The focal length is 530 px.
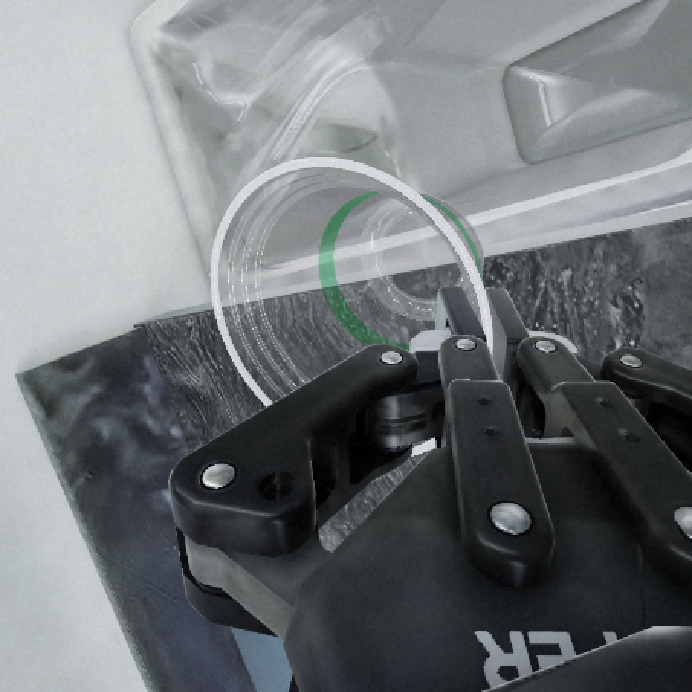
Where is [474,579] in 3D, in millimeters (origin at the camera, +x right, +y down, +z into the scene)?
(17, 30, 73)

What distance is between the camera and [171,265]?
20.65 inches

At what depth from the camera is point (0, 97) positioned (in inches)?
16.59

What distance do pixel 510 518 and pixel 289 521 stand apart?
1.26 inches

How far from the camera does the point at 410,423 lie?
4.82 inches

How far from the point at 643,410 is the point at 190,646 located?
1.643ft

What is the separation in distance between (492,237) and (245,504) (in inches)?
11.75

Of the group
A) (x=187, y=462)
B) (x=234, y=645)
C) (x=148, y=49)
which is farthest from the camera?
(x=234, y=645)

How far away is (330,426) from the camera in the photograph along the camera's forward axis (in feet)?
0.34

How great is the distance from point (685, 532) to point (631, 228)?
0.572ft

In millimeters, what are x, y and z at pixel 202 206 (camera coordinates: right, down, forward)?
(-140, -141, 525)

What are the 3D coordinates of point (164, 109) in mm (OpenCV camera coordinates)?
(-174, -232, 503)

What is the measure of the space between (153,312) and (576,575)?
0.49 metres

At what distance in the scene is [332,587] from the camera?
7.3cm

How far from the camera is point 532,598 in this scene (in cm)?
7.0

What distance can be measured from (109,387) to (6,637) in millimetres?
183

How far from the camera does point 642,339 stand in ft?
0.73

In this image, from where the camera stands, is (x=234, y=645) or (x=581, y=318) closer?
(x=581, y=318)

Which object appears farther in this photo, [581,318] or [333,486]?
[581,318]

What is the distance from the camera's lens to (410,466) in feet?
1.12

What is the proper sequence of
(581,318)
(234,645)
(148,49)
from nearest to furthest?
(581,318) → (148,49) → (234,645)

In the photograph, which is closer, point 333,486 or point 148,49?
point 333,486

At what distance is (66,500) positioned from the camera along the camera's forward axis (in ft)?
1.48
